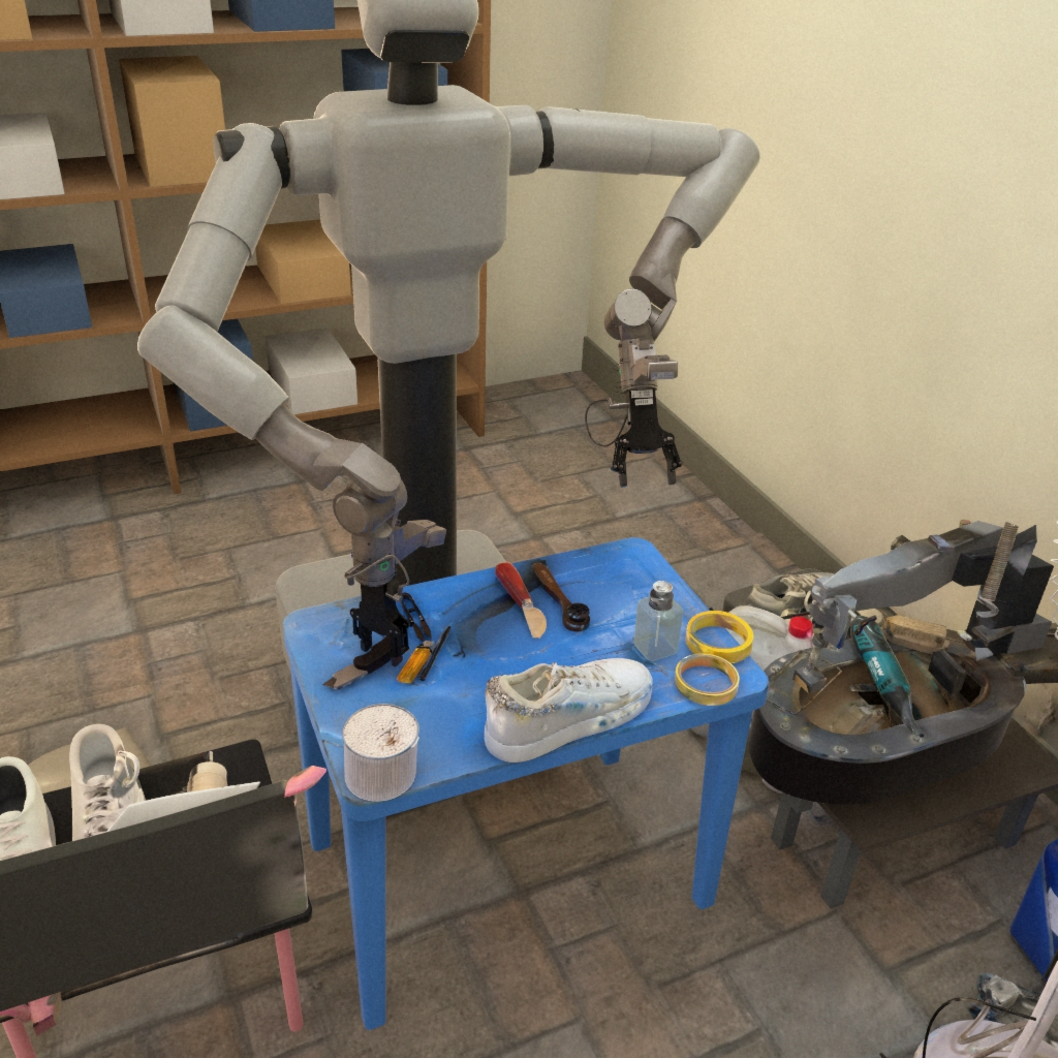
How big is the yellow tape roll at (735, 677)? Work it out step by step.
Real size ≈ 9.1 cm
Edge pixels: (675, 674), (738, 684)
Size in the image = √((738 − 675)² + (684 − 674)²) = 64 px
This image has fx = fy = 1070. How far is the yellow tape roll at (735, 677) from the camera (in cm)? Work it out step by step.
Depth = focal length × real size / size in the image = 1070 × 9.1 / 64 = 152.1 cm
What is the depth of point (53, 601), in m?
2.559
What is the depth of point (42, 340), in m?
2.602
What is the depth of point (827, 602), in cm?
156.4
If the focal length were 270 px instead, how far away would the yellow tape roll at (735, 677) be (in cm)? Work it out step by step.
Depth = focal length × real size / size in the image = 270 × 9.1 / 64 = 38.4 cm
